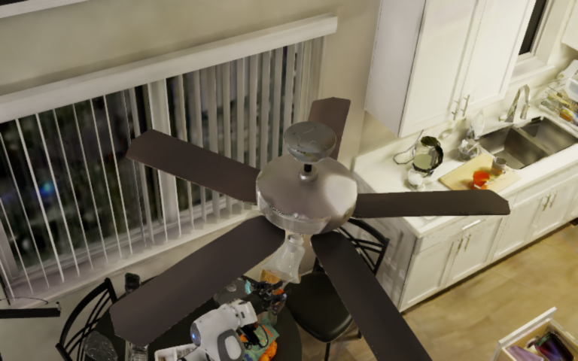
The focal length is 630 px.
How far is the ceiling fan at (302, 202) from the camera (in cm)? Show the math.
Physical size ~ 28.3 cm
Endpoints: (258, 175), (340, 226)
Size in pixels = sqrt((340 - 258)**2 + (226 - 175)**2) = 97 px
Distance from the camera = focal length * physical size / size in pixels = 630 * 28.3 / 97 = 183.8 cm
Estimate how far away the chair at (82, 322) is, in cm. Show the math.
Physical size ~ 45.7 cm
Endpoints: (62, 357), (110, 279)
Size in pixels = sqrt((110 - 62)**2 + (357 - 279)**2) = 92 px
Distance from the camera = focal length * physical size / size in pixels = 630 * 45.7 / 92 = 312.9 cm
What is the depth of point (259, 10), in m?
2.881
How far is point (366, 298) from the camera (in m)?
1.668
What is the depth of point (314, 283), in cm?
385.0
